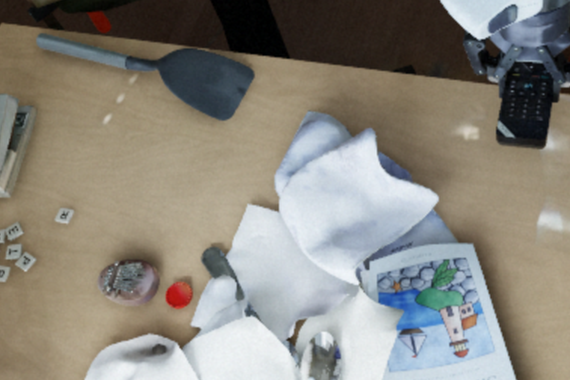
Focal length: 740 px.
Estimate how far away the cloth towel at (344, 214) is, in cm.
88.3
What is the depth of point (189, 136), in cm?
95.7
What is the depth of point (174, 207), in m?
0.907
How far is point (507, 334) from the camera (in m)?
0.768
